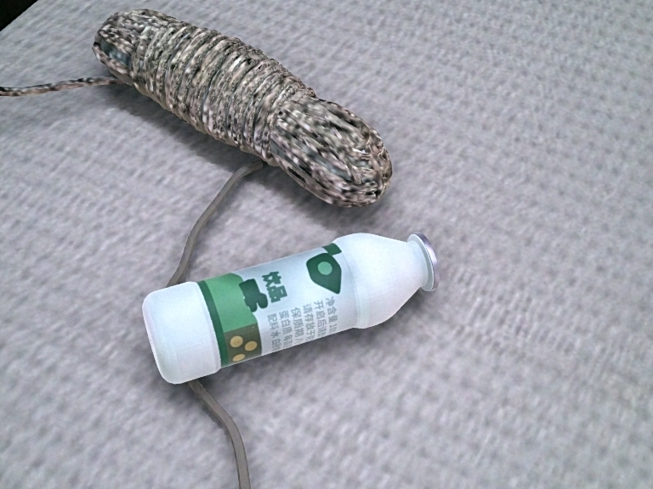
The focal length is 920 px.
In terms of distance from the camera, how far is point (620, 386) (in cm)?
35.8

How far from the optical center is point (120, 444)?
0.347m

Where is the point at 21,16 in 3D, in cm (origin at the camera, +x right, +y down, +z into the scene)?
(-16.5, -12.3, 49.8)

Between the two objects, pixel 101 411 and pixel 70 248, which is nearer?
pixel 101 411

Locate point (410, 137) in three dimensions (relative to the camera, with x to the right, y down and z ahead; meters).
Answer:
(0.040, -0.051, 0.441)

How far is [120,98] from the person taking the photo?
0.457m

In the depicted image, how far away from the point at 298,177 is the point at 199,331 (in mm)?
97

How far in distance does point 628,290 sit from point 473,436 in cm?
9.7

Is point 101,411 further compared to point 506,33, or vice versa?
point 506,33

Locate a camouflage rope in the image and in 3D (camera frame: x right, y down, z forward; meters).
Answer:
[347, 151], at (0.009, -0.039, 0.385)

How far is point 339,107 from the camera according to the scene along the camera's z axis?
40.6 centimetres

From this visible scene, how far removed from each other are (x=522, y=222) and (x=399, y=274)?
3.26 inches

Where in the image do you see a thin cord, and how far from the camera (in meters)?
[177,273], 0.387 meters

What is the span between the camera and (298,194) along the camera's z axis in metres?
0.419

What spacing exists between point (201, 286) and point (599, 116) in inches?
8.78

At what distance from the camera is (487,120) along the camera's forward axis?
44.8 cm

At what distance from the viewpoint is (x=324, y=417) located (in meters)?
0.353

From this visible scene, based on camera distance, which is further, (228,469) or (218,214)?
(218,214)

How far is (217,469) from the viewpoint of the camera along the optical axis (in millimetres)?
341
